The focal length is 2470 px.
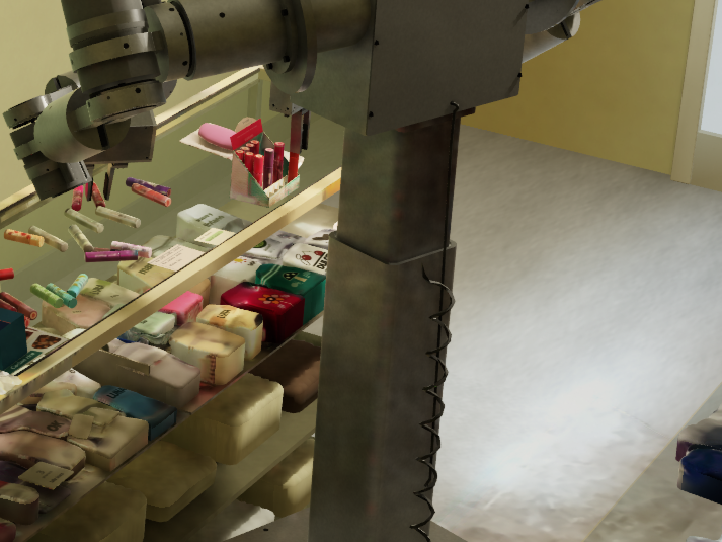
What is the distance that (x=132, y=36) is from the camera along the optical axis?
11.096ft

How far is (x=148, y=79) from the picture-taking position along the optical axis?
3.407m

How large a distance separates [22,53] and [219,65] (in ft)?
7.669

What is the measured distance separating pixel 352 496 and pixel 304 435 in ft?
2.566

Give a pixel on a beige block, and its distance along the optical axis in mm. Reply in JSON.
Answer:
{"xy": [109, 447], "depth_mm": 3945}

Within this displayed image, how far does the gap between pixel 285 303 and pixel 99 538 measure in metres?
0.554

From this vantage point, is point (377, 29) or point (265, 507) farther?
point (265, 507)

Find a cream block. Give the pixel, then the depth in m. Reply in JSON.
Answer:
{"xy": [203, 354], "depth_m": 4.226}

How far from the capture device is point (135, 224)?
4.174 m

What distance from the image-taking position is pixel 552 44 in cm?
417.4

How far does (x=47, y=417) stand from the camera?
402.6 cm

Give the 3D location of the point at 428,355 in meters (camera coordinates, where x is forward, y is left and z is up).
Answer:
(3.827, -0.105, -0.130)

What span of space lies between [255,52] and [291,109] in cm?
77.4

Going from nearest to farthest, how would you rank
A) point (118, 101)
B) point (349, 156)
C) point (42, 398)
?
point (118, 101) < point (349, 156) < point (42, 398)

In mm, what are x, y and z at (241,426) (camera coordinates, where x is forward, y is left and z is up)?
(4567, 221, -286)

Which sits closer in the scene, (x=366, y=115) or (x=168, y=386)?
(x=366, y=115)

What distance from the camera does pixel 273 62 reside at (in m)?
3.544

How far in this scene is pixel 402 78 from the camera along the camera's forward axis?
3.599m

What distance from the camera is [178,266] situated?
4047mm
